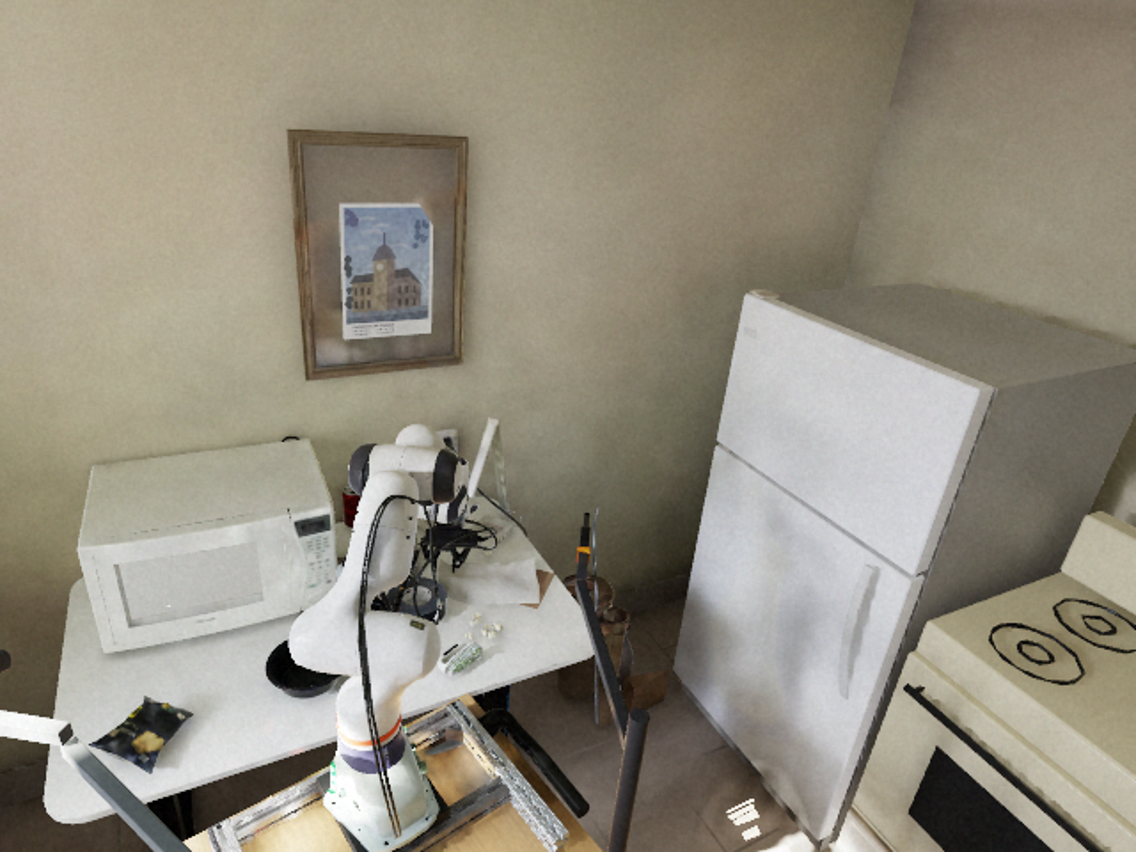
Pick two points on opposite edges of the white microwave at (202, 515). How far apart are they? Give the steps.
True size: about 47.7 cm
Edge pixels: (192, 452), (222, 630)
Apparent size = sqrt((222 - 192)^2 + (630 - 452)^2) = 181 px
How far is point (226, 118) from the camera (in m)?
1.647
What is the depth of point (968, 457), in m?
1.579
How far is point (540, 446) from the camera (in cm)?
247.8
